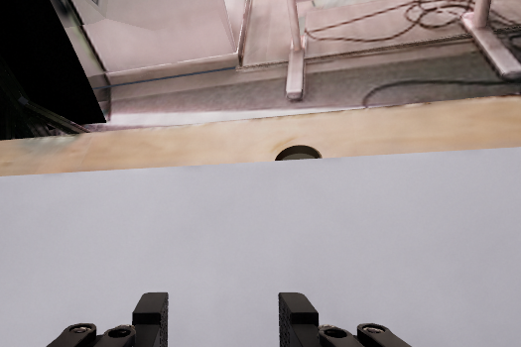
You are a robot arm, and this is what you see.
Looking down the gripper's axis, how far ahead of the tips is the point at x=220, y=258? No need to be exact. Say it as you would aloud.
twenty-one centimetres
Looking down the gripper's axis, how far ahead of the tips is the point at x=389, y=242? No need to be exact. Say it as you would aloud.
eighteen centimetres
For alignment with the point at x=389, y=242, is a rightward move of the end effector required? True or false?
true
